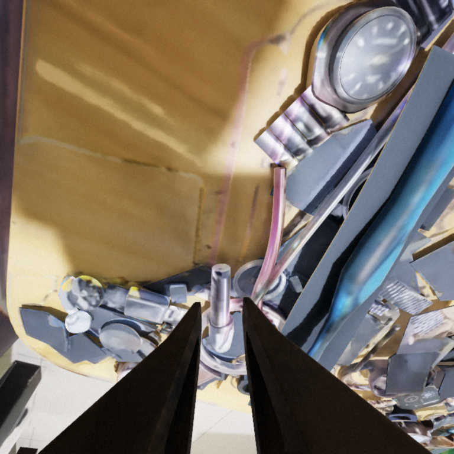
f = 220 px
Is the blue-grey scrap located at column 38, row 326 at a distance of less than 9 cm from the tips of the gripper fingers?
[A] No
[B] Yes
[A]
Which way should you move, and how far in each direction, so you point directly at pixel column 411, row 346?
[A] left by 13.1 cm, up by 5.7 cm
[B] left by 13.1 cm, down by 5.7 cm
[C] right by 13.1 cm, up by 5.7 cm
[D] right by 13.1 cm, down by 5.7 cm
[D]
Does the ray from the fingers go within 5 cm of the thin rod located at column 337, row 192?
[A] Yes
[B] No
[B]
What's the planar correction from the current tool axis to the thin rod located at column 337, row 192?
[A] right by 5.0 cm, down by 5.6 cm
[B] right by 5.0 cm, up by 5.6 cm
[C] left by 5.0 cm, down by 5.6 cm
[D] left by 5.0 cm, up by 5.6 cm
[B]
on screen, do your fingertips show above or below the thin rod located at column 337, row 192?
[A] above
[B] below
[B]
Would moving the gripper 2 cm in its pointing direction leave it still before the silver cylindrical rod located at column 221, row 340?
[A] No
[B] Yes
[A]
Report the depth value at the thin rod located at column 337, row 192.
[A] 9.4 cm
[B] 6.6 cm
[A]
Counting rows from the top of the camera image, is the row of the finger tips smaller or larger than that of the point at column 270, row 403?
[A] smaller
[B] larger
[A]
